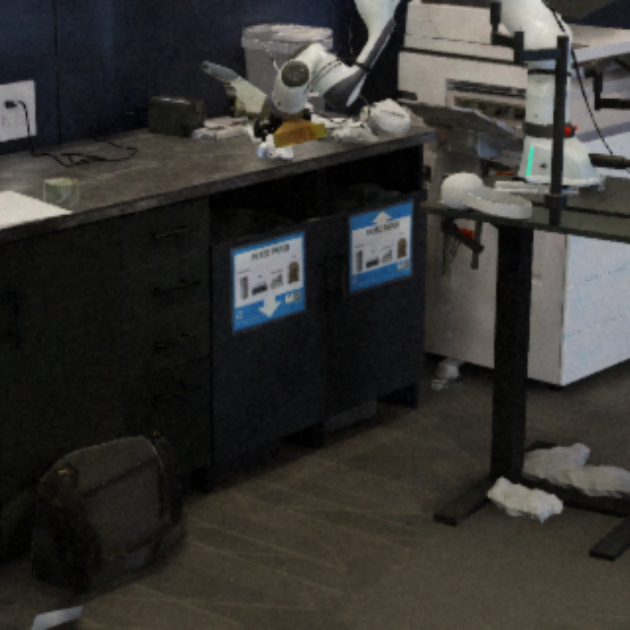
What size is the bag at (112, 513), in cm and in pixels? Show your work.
Actual span: about 38.3 cm
Edge pixels: (31, 534), (180, 497)
Span in pixels = sqrt((180 - 31)^2 + (534 - 497)^2) = 154 px
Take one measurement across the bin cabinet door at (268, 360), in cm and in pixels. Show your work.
Actual span: about 59.5 cm
Edge pixels: (268, 230), (268, 442)
Span in pixels = 442 - 230 = 212 px
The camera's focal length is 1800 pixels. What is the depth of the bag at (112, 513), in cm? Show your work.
Distance from the camera = focal length * actual span / span in pixels = 1800 * 38.3 / 154 = 447.7 cm
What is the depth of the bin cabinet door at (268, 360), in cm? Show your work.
Distance from the camera = focal length * actual span / span in pixels = 1800 * 59.5 / 212 = 505.2 cm
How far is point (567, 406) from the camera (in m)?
5.502
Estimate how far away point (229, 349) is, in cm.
473.8
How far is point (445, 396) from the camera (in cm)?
559.5
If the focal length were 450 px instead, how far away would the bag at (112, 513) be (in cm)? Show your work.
Distance from the camera = focal length * actual span / span in pixels = 450 * 38.3 / 154 = 111.9 cm
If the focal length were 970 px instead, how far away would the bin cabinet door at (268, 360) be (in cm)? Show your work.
Distance from the camera = focal length * actual span / span in pixels = 970 * 59.5 / 212 = 272.2 cm
